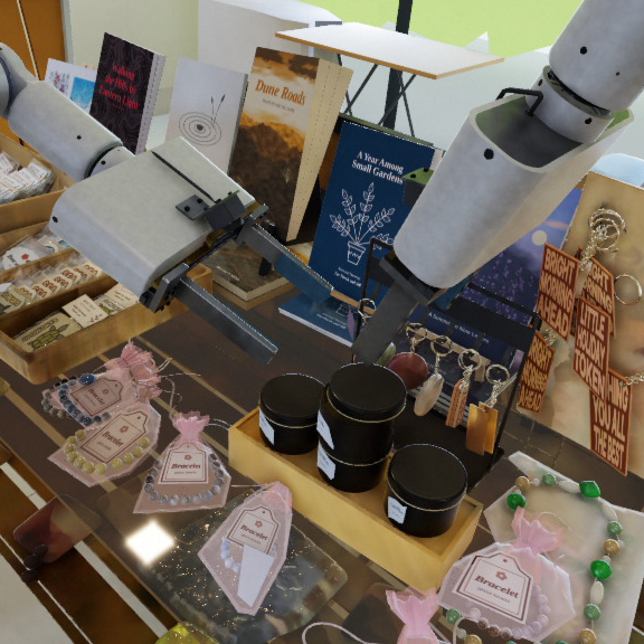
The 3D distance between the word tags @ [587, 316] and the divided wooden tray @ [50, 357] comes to 568 millimetres.
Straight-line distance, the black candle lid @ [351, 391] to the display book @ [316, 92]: 454 millimetres.
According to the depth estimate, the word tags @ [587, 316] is 620 millimetres from the camera.
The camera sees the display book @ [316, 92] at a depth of 822 millimetres.
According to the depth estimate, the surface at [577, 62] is 316 millimetres from the camera.
